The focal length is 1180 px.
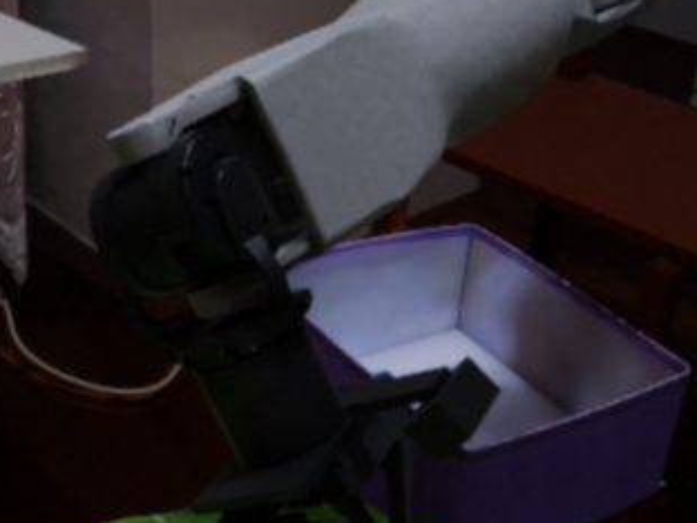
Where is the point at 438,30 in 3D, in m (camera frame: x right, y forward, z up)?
(0.049, 0.641, 0.122)

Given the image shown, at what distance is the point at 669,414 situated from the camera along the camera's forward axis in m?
0.971

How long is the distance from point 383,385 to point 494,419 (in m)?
0.570

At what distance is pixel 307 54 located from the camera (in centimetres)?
56.3

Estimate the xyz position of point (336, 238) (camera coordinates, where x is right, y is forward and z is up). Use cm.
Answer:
(-0.6, 56.7, 1.1)

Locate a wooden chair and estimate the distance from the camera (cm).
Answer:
(655, 153), 163.2 cm

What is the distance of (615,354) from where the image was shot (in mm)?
1039

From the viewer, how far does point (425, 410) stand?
0.509 m

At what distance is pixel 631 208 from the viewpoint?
1.461 metres

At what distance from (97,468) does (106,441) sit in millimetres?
67

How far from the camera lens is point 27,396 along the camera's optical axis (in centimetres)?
191.8

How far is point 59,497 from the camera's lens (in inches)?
67.05

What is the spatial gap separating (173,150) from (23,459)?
1.368 metres

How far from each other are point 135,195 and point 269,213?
59 mm

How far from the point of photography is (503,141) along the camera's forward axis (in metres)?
1.626
